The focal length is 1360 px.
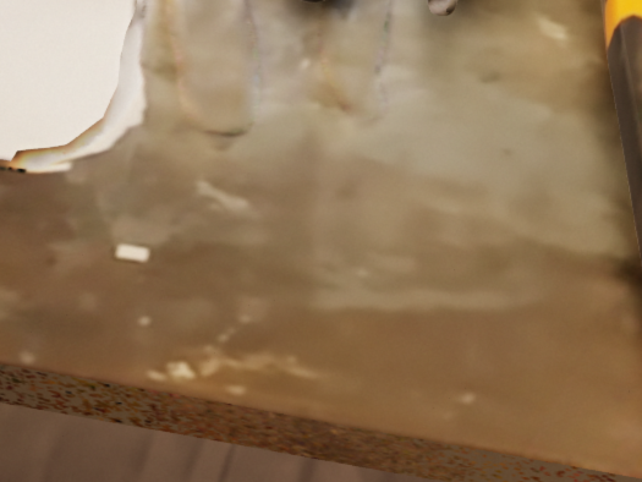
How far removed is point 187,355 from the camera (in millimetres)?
316

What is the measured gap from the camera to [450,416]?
30.8 cm

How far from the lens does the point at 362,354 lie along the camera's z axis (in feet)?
1.041

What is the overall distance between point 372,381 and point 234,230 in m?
0.053

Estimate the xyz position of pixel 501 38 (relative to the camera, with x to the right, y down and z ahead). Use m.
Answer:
(0.051, -0.057, 0.380)

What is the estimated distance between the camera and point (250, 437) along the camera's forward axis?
1.046 ft

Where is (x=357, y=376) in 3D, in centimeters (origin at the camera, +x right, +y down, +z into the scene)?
(0.9, 3.1, 31.4)

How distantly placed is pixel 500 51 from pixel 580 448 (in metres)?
0.123

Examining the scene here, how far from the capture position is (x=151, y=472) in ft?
3.717

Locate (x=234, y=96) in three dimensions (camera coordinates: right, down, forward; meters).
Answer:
(-0.022, -0.038, 0.362)

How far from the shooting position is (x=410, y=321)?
323mm

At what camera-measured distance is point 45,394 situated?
0.320m

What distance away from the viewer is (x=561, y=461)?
302mm

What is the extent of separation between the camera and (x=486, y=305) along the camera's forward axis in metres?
0.326

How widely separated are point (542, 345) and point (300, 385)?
0.058 m

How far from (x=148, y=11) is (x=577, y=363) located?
154 millimetres
